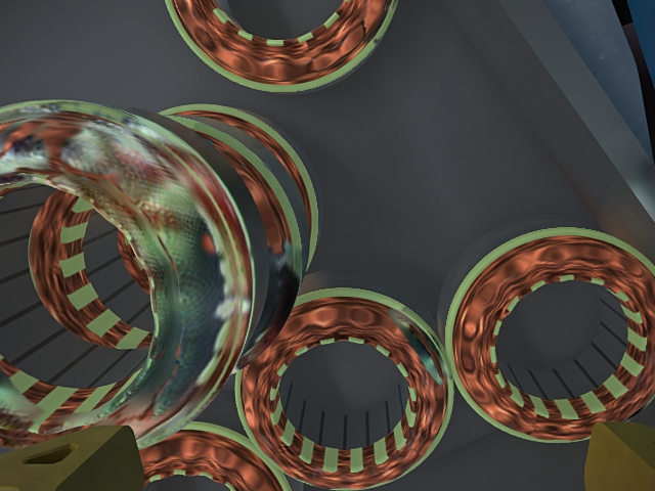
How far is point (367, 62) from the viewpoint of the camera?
0.33 metres

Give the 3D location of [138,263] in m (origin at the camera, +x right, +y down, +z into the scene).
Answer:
(-0.091, 0.009, 0.291)

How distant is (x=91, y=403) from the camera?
7.04 inches

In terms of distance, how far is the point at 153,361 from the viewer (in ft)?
0.54

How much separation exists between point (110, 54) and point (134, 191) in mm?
208

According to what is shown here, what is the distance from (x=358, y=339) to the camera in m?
0.29

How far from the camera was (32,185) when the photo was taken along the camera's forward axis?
7.43 inches

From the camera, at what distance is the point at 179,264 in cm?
16.3

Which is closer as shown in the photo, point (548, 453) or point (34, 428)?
point (34, 428)

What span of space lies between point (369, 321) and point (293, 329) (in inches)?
1.45

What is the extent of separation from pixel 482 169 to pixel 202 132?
16.9cm

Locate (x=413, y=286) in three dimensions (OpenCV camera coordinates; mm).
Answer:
(50, 24, 348)

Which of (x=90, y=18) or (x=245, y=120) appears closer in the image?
(x=245, y=120)

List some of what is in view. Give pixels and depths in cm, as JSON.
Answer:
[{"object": "stator", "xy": [205, 24], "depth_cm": 26.9}]

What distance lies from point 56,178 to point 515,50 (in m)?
0.19

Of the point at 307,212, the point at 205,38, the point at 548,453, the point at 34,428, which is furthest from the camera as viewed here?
the point at 548,453

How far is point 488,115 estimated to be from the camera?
1.073ft

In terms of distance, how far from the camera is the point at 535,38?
0.773 ft
